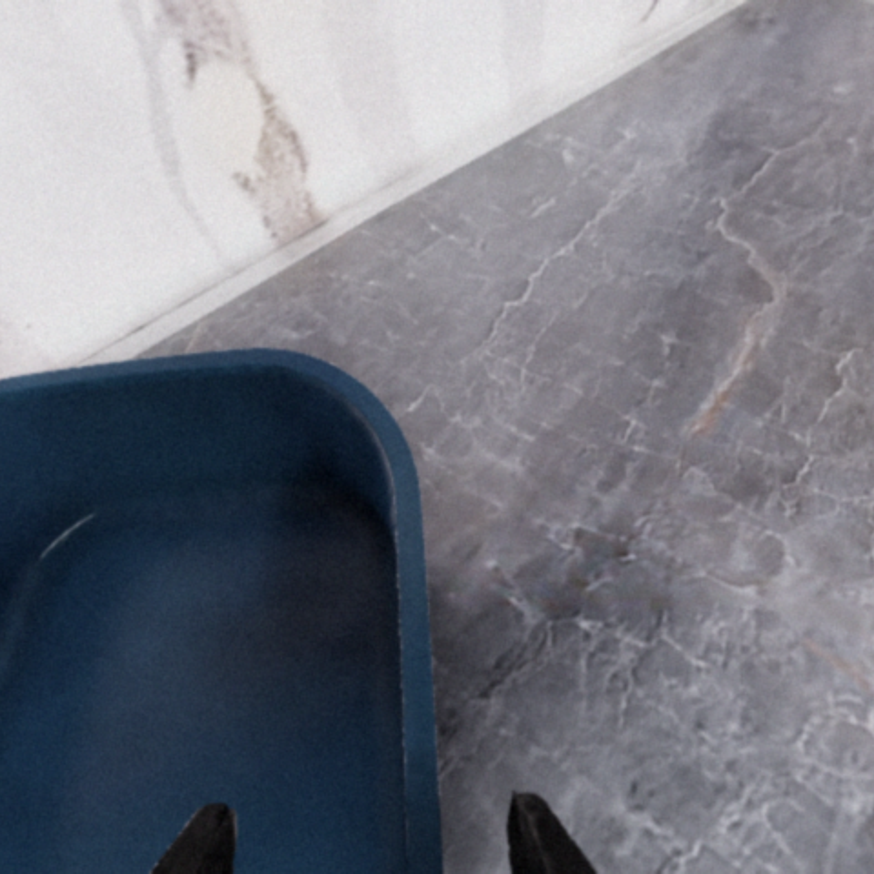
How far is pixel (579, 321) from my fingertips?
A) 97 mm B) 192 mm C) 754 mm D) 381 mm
B
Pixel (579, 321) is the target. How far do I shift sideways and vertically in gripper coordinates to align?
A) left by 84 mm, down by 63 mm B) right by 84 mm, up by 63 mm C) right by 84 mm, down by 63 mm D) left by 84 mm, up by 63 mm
B
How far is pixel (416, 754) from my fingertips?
15 mm
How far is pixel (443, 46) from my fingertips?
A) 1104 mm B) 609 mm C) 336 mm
C
